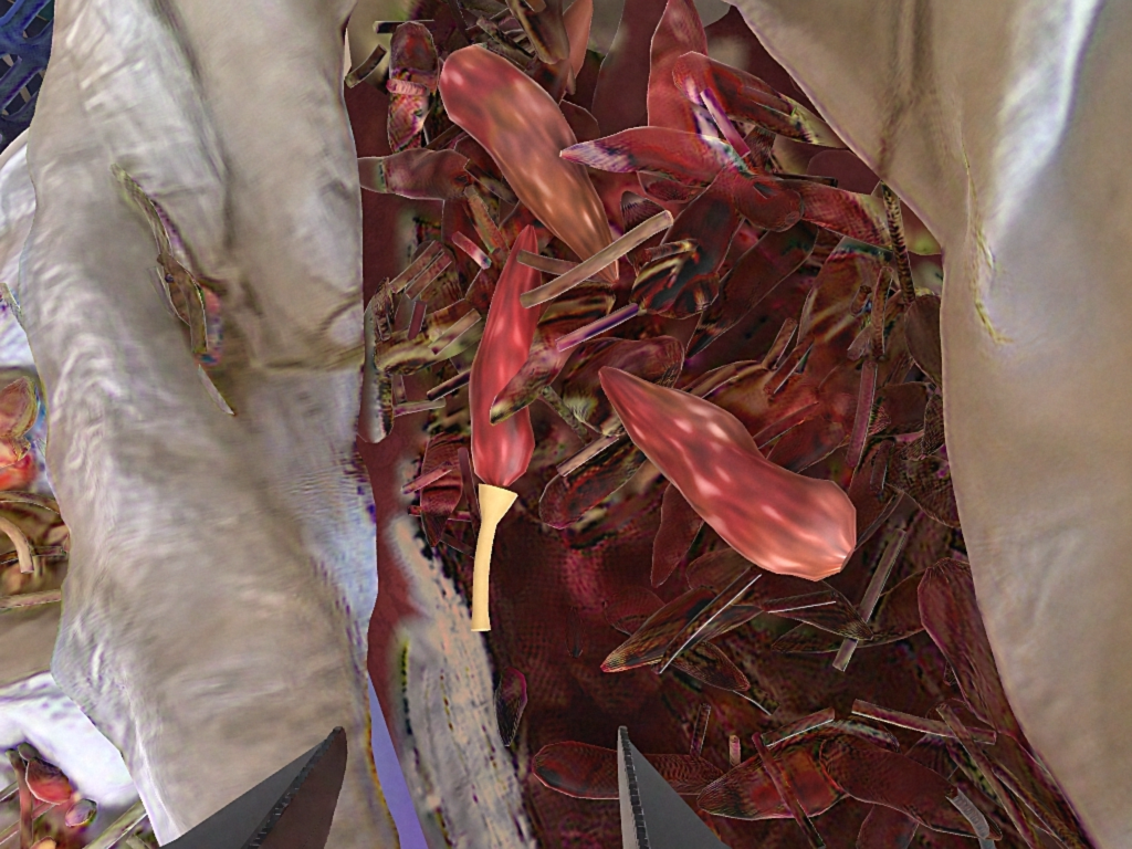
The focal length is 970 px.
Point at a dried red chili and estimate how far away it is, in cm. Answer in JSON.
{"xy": [752, 505], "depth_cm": 21.5}
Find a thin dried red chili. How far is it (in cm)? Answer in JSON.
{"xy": [514, 442], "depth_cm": 24.6}
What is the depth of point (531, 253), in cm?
25.0
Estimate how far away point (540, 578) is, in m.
0.297
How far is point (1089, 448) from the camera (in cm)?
17.1
